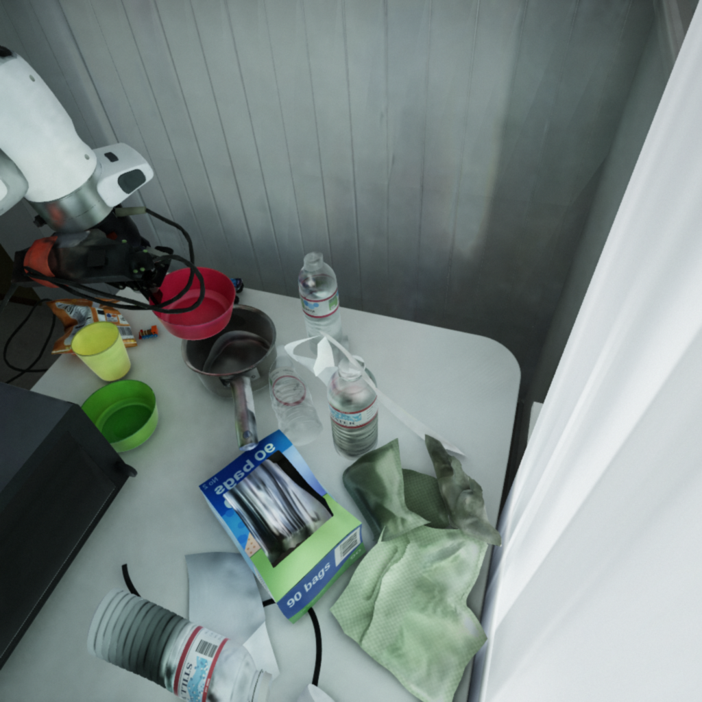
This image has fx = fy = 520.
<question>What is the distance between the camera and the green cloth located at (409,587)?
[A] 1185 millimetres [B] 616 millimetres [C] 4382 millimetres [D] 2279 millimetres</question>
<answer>B</answer>
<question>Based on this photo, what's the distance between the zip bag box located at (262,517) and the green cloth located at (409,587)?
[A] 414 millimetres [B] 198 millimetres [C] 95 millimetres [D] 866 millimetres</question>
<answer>B</answer>
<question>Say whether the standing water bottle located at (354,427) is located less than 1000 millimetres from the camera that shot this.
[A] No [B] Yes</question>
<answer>B</answer>
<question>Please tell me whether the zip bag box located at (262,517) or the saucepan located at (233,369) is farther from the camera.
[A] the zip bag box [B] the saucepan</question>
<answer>B</answer>
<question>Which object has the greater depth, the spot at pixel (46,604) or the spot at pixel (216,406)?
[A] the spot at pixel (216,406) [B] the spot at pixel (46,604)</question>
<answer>A</answer>
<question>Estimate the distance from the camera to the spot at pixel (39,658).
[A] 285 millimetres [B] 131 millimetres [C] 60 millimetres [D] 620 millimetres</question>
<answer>D</answer>
